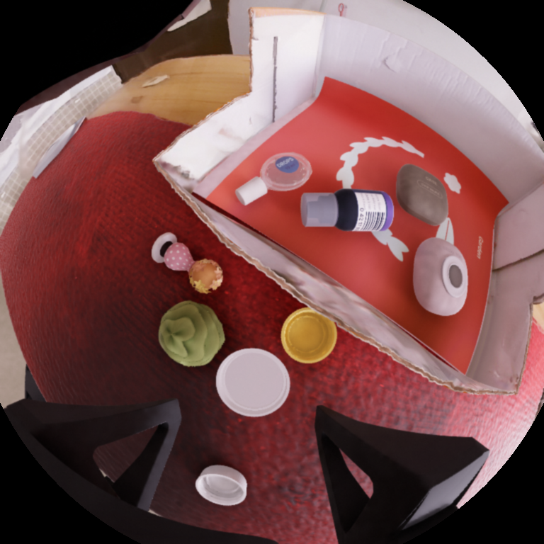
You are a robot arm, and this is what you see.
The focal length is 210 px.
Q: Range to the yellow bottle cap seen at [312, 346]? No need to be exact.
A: 12 centimeters
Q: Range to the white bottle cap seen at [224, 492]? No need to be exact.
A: 9 centimeters
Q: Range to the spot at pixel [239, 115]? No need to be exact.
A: 13 centimeters
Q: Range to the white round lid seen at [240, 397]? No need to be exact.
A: 11 centimeters
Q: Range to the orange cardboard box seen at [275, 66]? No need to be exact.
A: 11 centimeters
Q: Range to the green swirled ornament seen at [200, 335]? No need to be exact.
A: 10 centimeters
